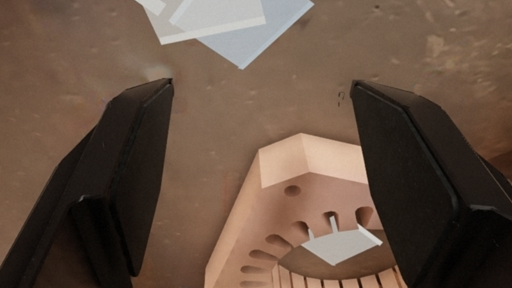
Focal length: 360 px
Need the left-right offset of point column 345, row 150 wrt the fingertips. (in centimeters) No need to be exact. 4 cm to the right
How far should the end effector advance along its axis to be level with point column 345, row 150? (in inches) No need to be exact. about 1 in
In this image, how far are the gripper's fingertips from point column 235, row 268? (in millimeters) about 110 mm
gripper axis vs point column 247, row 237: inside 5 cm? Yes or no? no
